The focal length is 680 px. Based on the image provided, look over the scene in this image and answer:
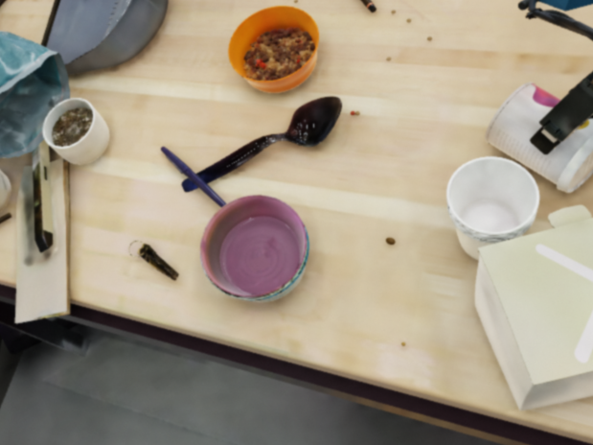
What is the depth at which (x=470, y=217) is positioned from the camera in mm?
758

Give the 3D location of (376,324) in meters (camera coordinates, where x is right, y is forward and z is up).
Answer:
(0.083, 0.765, -0.107)

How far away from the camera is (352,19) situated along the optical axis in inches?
36.34

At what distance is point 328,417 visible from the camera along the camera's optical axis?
1.70m

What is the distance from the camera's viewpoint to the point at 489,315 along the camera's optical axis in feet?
2.20

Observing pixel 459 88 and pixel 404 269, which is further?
pixel 459 88

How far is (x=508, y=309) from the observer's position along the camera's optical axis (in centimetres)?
58.8

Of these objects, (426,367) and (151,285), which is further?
(151,285)

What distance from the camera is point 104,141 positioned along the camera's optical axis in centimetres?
91.1

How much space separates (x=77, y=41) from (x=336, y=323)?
58.8cm

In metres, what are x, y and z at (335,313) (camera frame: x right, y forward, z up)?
(0.040, 0.778, -0.098)

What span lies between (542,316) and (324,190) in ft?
1.04

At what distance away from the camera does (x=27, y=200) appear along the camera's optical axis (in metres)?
0.91

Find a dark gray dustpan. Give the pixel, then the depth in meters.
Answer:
[91,28], 1.006 meters

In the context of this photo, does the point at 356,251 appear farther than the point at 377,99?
No

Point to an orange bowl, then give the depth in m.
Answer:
[285,19], 0.909 m

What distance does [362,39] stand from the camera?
90.7 cm

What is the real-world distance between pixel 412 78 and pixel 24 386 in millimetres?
1510

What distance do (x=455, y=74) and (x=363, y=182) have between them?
17.7 centimetres
